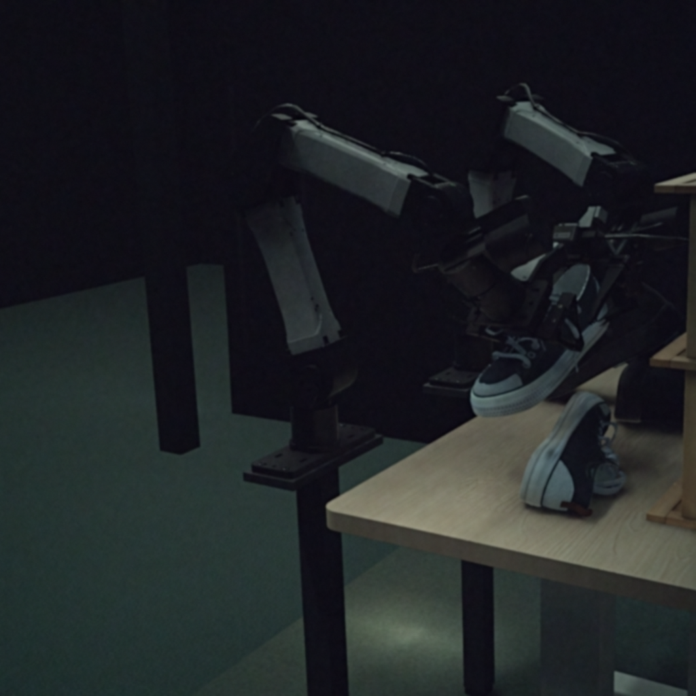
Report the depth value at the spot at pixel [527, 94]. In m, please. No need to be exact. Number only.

1.6

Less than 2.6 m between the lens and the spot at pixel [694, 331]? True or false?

true

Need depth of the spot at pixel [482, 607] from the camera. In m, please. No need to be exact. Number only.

1.9

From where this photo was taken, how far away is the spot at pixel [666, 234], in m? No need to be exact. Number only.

1.4

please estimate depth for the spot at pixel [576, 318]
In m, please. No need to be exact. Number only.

1.3

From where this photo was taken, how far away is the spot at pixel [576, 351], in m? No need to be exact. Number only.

1.3

